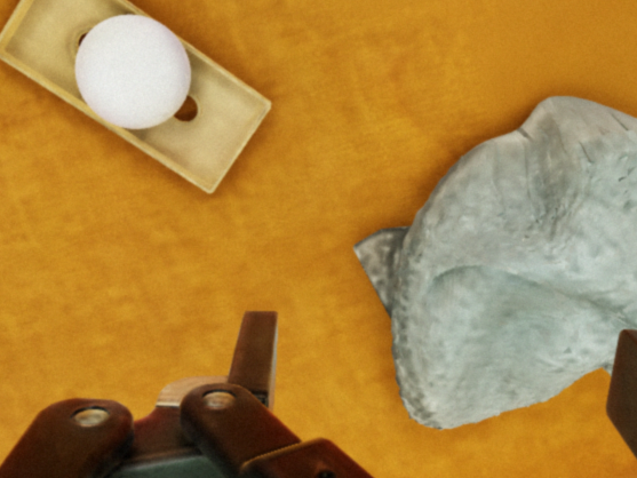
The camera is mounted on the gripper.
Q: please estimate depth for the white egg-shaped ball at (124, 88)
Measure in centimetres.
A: 22.7 cm
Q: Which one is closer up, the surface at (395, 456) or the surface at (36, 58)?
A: The surface at (36, 58)
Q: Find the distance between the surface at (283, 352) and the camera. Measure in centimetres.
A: 29.4 cm
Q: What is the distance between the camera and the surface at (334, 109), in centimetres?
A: 27.0 cm
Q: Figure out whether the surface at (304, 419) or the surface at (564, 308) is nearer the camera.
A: The surface at (564, 308)
